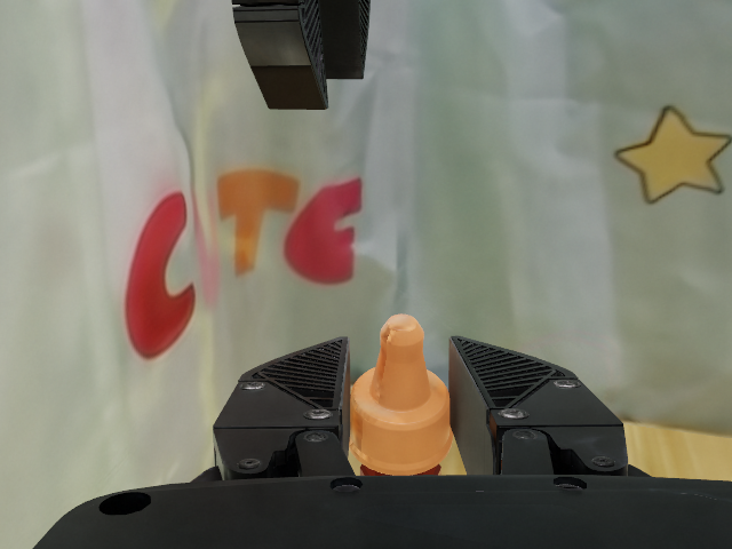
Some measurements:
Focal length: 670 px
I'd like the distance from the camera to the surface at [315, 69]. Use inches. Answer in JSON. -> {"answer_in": 10.4}
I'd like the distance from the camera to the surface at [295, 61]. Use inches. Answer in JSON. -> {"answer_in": 10.2}
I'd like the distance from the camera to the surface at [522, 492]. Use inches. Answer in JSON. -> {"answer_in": 2.8}
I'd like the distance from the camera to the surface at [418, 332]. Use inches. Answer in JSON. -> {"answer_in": 7.1}
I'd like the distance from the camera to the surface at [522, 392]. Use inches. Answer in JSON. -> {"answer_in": 6.0}
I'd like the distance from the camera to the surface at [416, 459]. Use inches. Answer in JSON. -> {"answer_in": 7.4}
